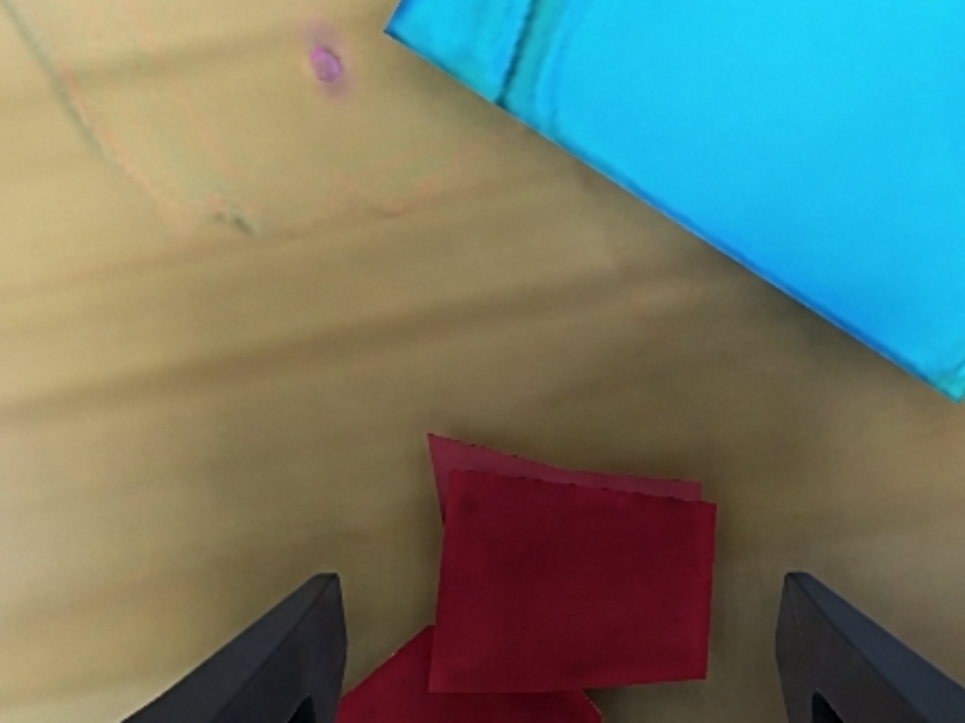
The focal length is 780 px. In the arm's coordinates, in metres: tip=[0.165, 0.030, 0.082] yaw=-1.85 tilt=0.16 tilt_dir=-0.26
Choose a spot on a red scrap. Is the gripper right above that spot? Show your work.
Red scrap: pixel (550, 628)
Going straight down, the gripper lands at: (562, 570)
Error right in the picture ≈ -0.001 m
Error up in the picture ≈ -0.010 m
Picture right, in the arm's axes = (cos(yaw), sin(yaw)) = (cos(-1.85), sin(-1.85)) = (-0.276, -0.961)
Picture up, in the arm's axes = (-sin(yaw), cos(yaw)) = (0.961, -0.276)
Move = error right × picture right + error up × picture up = -0.001 × (-0.276, -0.961) + (-0.010) × (0.961, -0.276) = (-0.009, 0.004) m
Goal = tip + move = (0.165, 0.030) + (-0.009, 0.004) = (0.156, 0.034) m
Length of the move = √((-0.009)² + 0.004²) = 0.010 m
Lined up (within 0.02 m)? 0.010 < 0.02, so yes
